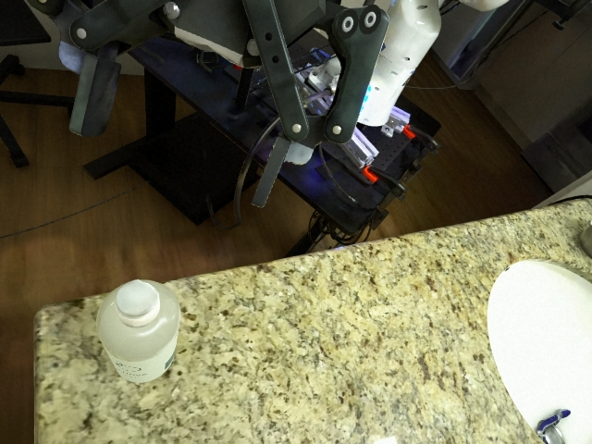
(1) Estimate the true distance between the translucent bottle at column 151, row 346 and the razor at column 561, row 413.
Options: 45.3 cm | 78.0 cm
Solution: 78.0 cm
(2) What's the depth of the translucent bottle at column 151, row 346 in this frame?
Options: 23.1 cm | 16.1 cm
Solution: 23.1 cm
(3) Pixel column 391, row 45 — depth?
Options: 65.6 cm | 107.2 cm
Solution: 65.6 cm
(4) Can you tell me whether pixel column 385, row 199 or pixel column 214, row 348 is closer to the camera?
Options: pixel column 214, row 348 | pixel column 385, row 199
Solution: pixel column 214, row 348
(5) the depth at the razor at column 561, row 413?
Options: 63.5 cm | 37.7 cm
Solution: 63.5 cm
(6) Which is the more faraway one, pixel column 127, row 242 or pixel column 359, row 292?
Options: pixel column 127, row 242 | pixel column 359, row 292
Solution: pixel column 127, row 242
